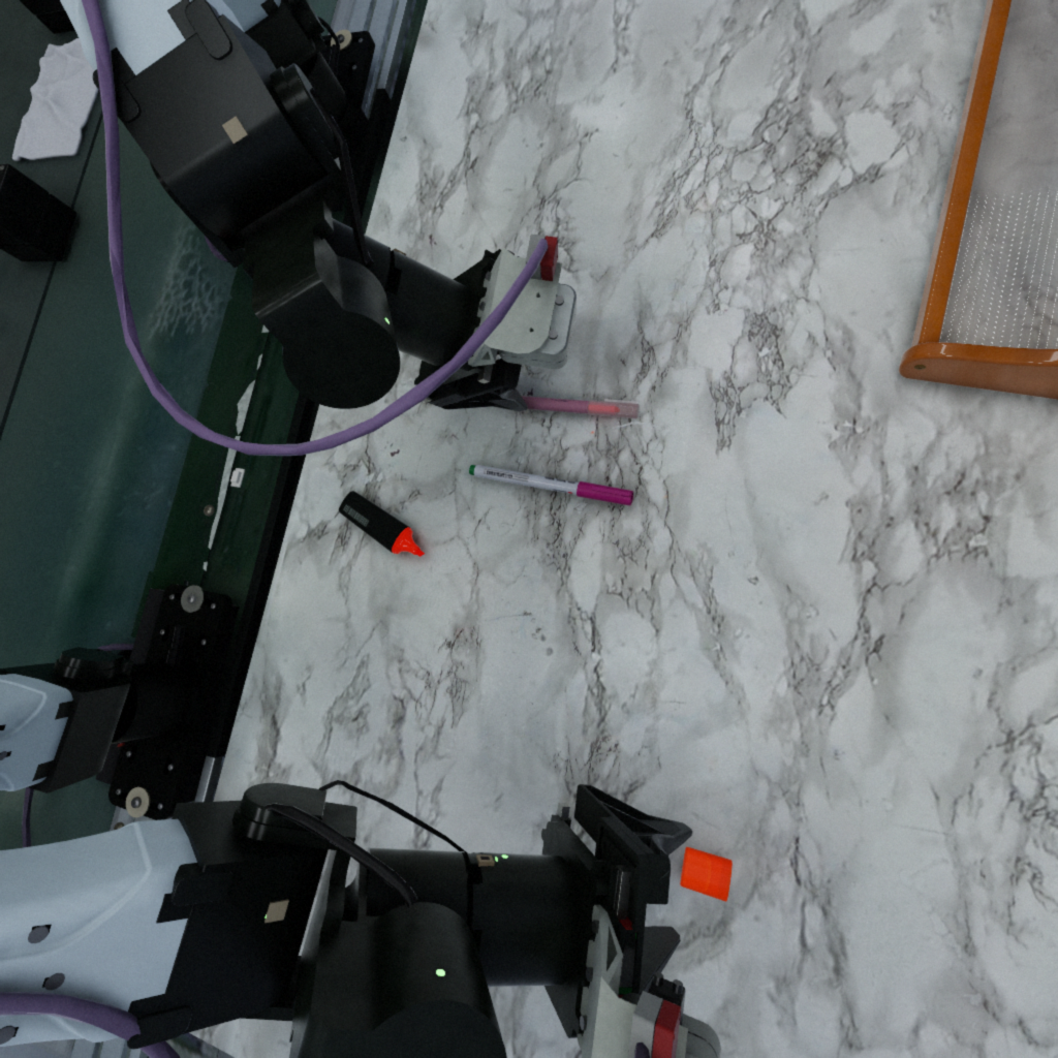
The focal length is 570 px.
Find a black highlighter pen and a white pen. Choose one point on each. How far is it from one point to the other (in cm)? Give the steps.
Black highlighter pen: pixel (381, 526), depth ≈ 50.2 cm
White pen: pixel (485, 471), depth ≈ 49.1 cm
Gap across the image ≈ 10.3 cm
Depth gap = 50.2 - 49.1 = 1.1 cm
Distance = √(gap across the image² + depth gap²) = √(10.3² + 1.1²) = 10.4 cm
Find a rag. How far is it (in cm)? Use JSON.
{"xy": [61, 80], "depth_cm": 74.5}
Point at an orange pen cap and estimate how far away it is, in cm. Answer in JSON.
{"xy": [694, 875], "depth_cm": 39.0}
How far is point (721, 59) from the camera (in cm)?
52.1
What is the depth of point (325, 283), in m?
0.26
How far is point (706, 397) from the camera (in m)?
0.47
